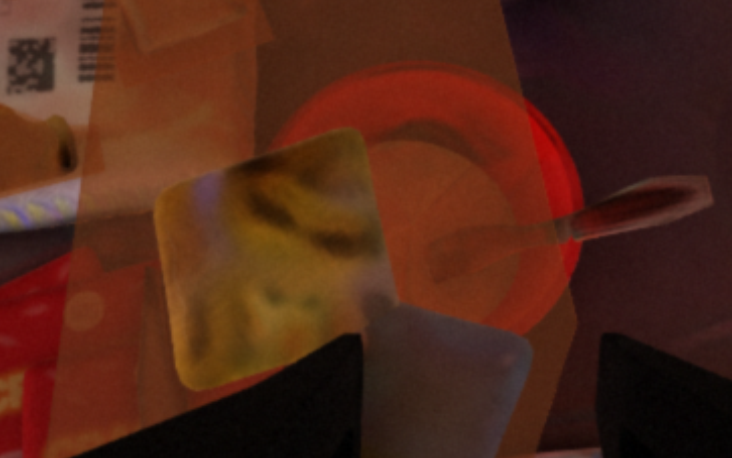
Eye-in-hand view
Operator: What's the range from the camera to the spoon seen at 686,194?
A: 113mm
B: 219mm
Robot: B
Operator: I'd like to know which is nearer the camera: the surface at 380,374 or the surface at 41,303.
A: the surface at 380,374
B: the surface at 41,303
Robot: A
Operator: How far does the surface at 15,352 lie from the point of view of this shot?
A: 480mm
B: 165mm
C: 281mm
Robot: C
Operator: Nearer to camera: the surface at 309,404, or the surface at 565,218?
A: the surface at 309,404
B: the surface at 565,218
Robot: A
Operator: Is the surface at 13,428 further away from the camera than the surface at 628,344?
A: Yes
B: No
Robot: A
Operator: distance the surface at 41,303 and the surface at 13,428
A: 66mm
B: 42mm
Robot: B
